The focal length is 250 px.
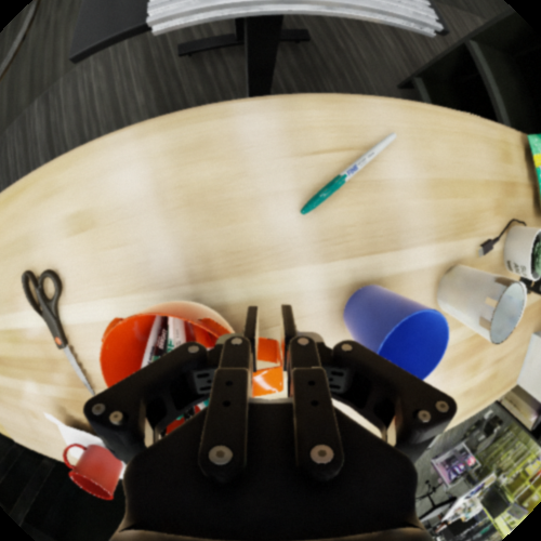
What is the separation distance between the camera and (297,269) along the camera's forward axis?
0.799ft

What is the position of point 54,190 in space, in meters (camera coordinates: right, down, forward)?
(-0.255, -0.094, 0.201)

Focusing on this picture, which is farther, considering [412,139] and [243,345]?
[412,139]

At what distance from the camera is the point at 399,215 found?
0.238m

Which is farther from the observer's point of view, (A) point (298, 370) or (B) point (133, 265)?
(B) point (133, 265)

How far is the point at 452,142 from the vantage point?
22.0cm

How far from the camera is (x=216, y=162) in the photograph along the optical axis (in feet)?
0.702

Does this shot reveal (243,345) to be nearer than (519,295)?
Yes

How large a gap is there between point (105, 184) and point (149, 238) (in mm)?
80

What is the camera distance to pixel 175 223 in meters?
0.224

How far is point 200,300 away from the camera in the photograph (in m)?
0.244

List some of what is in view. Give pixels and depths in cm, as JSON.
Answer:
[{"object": "black cables", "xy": [484, 249], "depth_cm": 24.7}, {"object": "dark red mug", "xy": [95, 478], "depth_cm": 22.3}, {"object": "black scissors", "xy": [52, 321], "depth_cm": 22.4}]

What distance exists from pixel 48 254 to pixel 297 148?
316mm

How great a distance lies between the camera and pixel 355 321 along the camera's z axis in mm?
215

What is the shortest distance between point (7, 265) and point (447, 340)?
0.543 meters

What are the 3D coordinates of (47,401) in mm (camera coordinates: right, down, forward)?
(-404, 240, 269)

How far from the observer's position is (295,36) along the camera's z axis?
33.32 inches

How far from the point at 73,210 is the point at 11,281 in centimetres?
18.0
